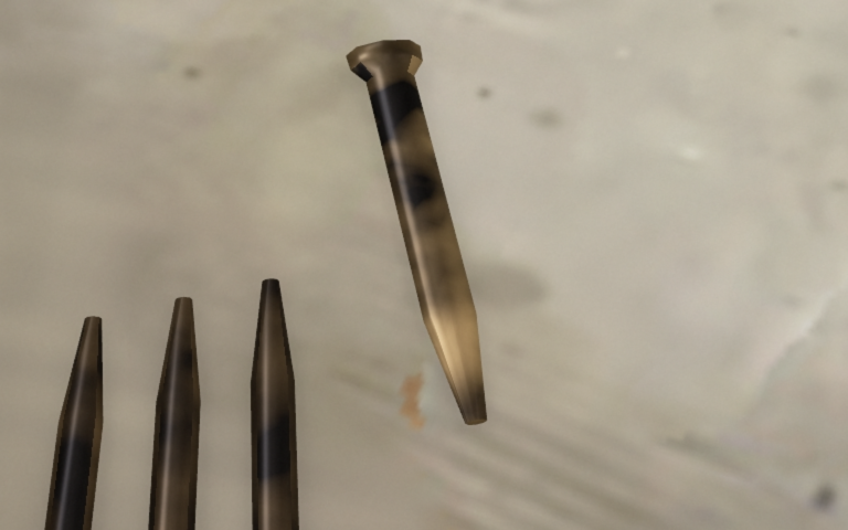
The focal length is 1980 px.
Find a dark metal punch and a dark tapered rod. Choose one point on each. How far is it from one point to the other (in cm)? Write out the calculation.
Dark metal punch: at (60, 511), depth ≈ 42.2 cm
Dark tapered rod: at (267, 388), depth ≈ 44.2 cm
Gap across the image ≈ 5.0 cm
Depth gap = 44.2 - 42.2 = 2.0 cm
Total distance = √(gap across the image² + depth gap²) = √(5.0² + 2.0²) = 5.4 cm
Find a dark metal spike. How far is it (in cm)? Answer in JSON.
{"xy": [401, 95], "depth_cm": 49.4}
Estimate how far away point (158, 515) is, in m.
0.421
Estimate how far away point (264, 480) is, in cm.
42.6
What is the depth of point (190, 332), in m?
0.453
